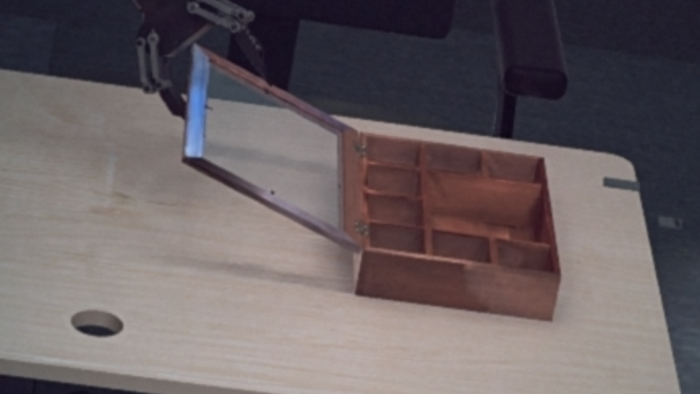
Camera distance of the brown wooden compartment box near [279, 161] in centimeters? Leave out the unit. 306
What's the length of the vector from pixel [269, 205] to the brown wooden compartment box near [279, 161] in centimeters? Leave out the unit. 10
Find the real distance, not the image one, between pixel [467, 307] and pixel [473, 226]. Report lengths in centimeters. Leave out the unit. 18
